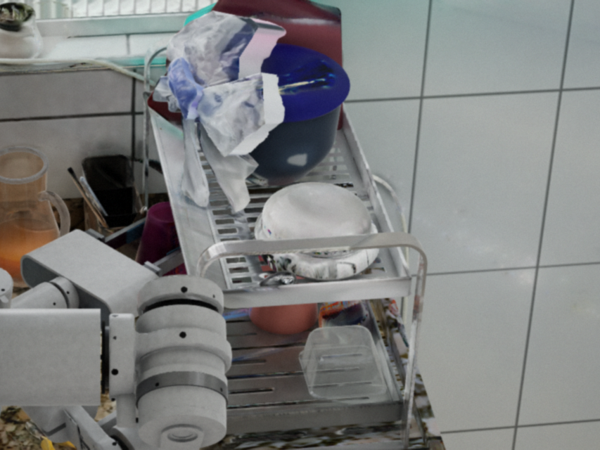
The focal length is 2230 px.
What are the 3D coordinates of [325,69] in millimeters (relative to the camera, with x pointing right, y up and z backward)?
(32, 195, -2816)

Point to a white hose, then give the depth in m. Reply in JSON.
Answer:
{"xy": [41, 61], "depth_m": 2.902}

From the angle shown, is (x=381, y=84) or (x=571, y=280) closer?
(x=381, y=84)

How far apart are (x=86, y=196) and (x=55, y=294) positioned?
21.7 cm

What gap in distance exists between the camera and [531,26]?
120.67 inches

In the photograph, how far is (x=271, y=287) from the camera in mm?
2603

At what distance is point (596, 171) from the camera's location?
3223 mm

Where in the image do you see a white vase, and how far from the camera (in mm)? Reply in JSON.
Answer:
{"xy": [13, 39], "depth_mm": 2919}

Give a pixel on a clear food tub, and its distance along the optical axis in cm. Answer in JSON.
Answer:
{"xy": [335, 349], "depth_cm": 278.8}

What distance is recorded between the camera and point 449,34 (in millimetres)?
3048

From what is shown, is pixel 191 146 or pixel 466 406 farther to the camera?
pixel 466 406

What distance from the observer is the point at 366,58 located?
3044mm

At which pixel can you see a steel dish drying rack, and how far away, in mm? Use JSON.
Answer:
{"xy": [334, 413], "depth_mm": 2724}

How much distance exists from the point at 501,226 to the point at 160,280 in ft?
3.84

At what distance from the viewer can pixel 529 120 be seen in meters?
3.15

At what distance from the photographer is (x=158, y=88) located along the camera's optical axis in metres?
2.79

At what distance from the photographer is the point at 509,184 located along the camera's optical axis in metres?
3.21

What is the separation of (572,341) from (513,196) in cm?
29.8

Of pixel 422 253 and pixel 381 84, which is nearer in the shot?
pixel 422 253

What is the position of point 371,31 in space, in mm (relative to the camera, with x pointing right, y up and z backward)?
(97, 261, -3023)

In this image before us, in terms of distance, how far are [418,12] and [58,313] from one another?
3.403 ft
